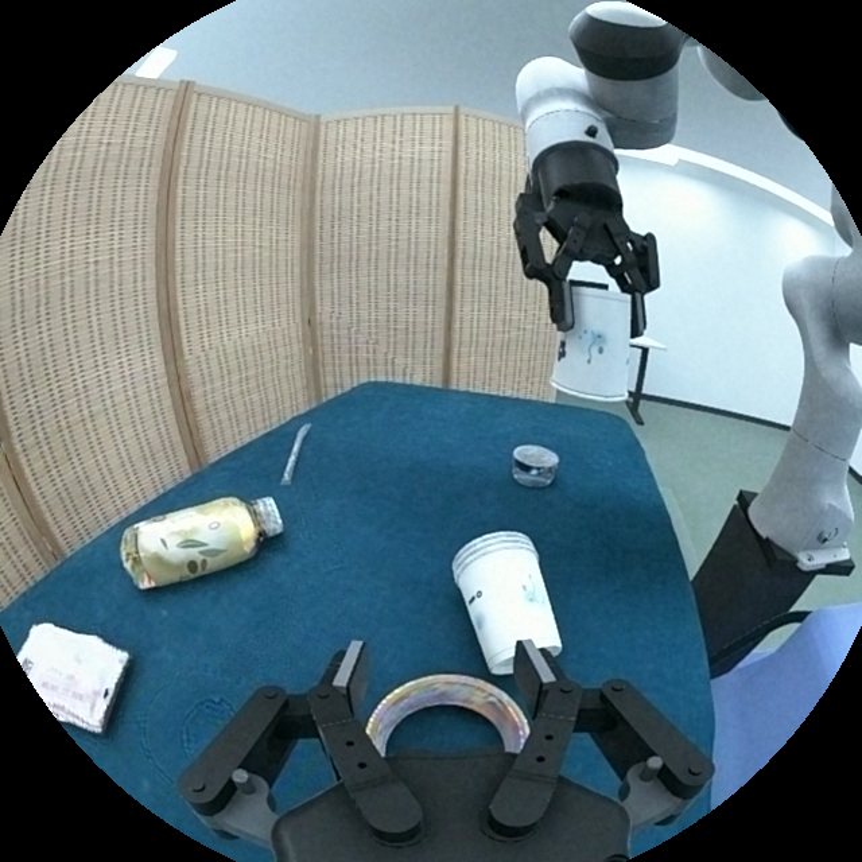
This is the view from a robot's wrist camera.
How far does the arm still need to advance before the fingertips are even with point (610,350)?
Roughly 7.8 centimetres ahead of the tips.
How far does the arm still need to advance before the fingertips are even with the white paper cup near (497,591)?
Roughly 8.1 centimetres ahead of the tips.
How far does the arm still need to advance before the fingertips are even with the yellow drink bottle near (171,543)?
Roughly 10.7 centimetres ahead of the tips.
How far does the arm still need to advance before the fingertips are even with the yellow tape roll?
Roughly 2.7 centimetres ahead of the tips.
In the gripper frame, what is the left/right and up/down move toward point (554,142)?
Shift 10.1 centimetres to the right and 35.9 centimetres up.
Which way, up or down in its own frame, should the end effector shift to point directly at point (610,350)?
Shift up.
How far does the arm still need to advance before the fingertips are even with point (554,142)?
Roughly 3.5 centimetres ahead of the tips.
